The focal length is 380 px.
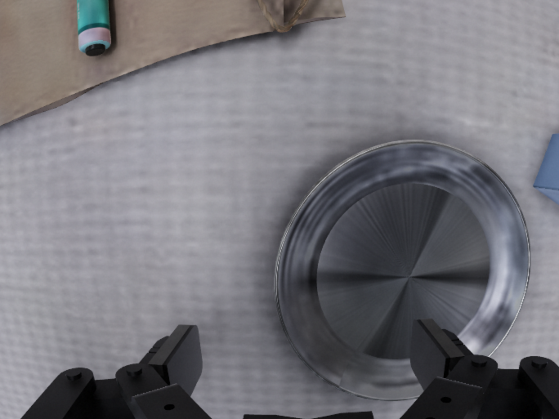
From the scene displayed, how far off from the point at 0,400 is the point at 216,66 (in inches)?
10.80

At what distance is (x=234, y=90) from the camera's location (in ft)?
0.573

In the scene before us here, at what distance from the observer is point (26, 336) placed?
193 millimetres

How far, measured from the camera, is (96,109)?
0.580 ft

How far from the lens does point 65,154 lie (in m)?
0.180

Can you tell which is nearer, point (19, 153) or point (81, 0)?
point (81, 0)

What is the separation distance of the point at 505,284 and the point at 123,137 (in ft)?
0.714

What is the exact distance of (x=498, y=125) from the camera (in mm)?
173

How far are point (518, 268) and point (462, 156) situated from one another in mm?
71

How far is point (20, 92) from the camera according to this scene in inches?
6.70

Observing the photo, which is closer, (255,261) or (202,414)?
(202,414)

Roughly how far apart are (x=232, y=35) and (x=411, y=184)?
0.369ft

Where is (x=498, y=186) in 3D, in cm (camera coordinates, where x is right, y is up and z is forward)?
(11.0, 1.3, 16.7)

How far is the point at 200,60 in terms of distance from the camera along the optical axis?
17.3 centimetres

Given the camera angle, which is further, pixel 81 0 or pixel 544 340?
pixel 544 340

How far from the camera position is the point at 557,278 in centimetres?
18.1

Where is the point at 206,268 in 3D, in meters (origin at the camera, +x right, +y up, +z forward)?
(-0.037, -0.029, 0.185)
